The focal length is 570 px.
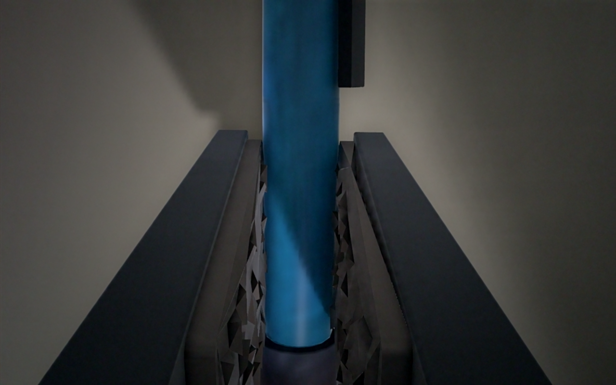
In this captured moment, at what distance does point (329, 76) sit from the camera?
7.0cm

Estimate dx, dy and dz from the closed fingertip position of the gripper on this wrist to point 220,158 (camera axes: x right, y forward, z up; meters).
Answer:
(-0.009, -0.016, 0.008)

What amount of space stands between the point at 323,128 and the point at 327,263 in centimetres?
1.8

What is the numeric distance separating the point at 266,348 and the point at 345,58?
40 mm

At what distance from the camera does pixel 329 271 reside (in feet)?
0.252

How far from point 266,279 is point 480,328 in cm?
4.4

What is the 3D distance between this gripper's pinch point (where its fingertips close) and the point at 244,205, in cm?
2.7

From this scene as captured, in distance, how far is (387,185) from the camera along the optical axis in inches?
2.34

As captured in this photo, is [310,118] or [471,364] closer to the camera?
[471,364]

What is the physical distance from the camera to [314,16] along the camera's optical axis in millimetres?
68

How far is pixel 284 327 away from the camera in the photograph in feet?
0.250

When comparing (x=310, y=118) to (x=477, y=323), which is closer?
(x=477, y=323)

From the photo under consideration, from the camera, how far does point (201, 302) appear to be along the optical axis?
4.0cm

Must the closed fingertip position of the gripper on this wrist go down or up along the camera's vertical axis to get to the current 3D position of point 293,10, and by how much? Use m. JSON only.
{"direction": "up", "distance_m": 0.025}

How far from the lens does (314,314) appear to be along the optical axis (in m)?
0.076

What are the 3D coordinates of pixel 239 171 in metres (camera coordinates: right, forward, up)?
(-0.008, 0.064, 0.002)

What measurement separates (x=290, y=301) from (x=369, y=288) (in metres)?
0.034

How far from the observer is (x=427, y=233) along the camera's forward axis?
0.161 feet

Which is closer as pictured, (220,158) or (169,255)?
(169,255)

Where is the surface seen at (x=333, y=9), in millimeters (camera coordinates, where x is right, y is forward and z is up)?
(3, 69, 22)

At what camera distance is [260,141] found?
75mm

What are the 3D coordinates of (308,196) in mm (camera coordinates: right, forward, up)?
(0, 72, 0)
